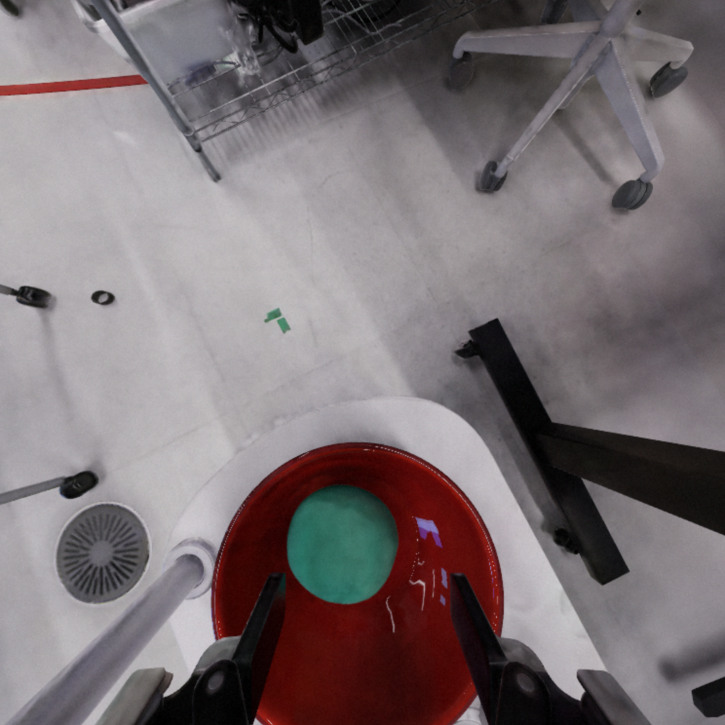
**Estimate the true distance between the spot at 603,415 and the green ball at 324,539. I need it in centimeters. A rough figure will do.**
Approximately 82 centimetres.

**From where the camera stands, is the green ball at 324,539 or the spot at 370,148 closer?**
The nearer one is the green ball at 324,539.

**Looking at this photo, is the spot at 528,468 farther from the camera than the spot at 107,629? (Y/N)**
Y

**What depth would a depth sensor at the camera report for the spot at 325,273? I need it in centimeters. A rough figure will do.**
It's 69 centimetres away.

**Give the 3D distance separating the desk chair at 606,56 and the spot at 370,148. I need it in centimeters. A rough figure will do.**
~56 centimetres

